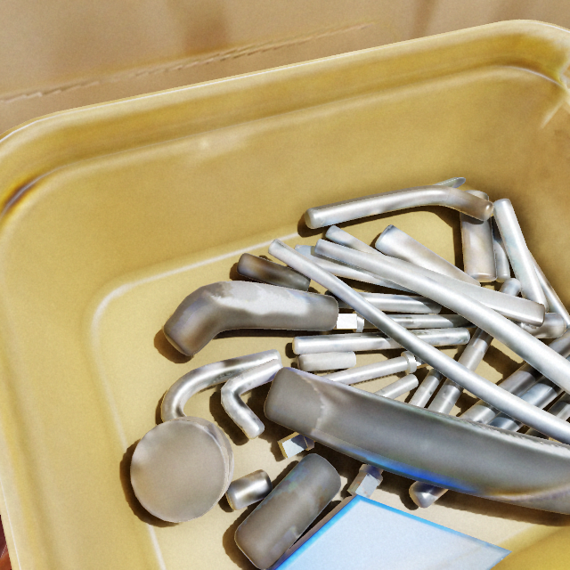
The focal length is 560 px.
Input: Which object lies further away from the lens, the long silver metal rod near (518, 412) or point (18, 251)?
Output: the long silver metal rod near (518, 412)
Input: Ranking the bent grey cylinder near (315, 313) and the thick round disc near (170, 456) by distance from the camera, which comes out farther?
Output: the bent grey cylinder
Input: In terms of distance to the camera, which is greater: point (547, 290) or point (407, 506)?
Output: point (547, 290)
